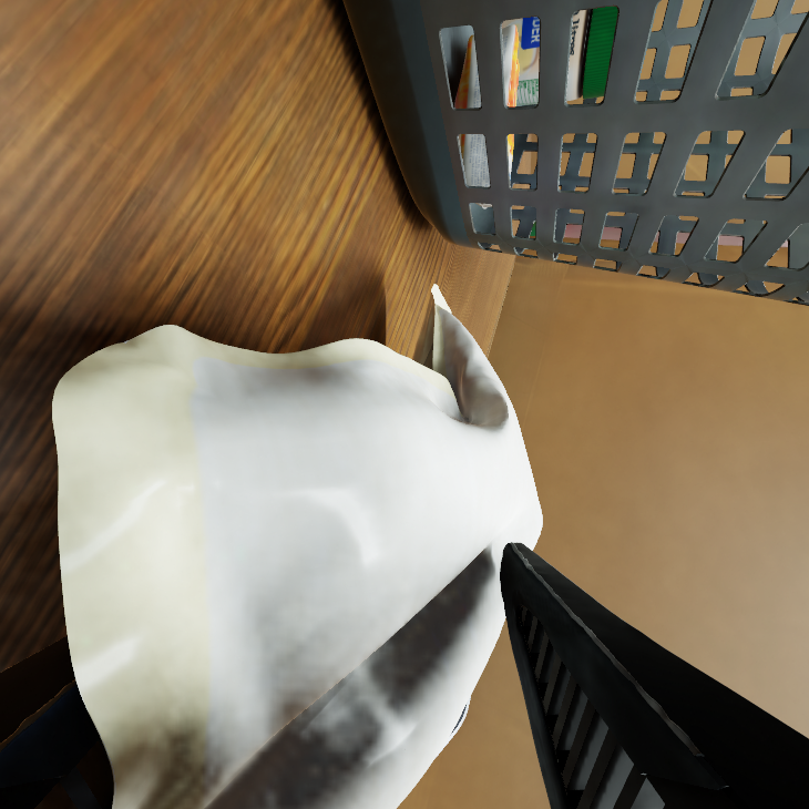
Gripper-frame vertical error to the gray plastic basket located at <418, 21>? Shift 15.3 cm up to line up.
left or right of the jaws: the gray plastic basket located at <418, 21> Easy: right.
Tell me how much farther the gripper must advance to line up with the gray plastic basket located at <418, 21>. About 9.3 cm, forward only.
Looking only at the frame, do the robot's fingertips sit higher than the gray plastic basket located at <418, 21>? No.
